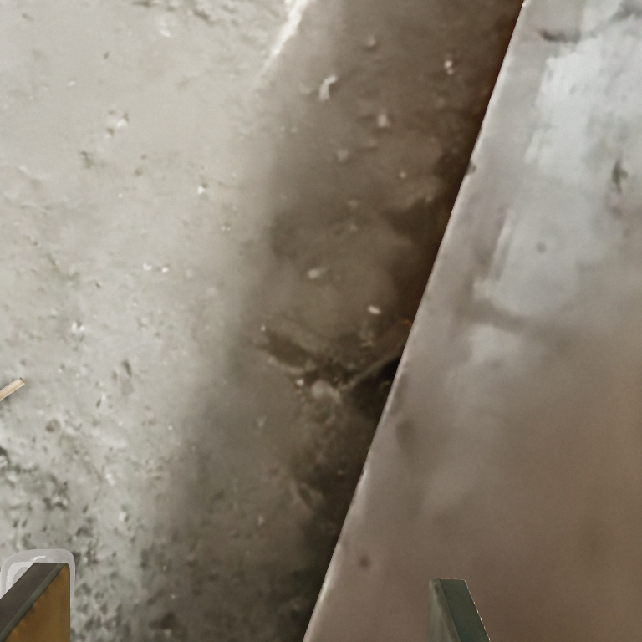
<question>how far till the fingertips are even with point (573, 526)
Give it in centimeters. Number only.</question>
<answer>36.6</answer>
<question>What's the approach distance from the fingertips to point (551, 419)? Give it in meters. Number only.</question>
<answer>0.395</answer>
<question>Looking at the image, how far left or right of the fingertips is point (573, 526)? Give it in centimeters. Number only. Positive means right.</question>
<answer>19.0</answer>
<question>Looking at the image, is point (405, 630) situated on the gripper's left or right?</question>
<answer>right</answer>
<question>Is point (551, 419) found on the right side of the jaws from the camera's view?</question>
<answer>Yes.</answer>
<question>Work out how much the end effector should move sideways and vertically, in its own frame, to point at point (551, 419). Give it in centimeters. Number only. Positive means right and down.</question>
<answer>(18.1, 6.2)</answer>
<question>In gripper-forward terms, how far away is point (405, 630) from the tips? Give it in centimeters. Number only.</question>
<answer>34.2</answer>
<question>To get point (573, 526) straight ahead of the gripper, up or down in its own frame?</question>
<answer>down</answer>
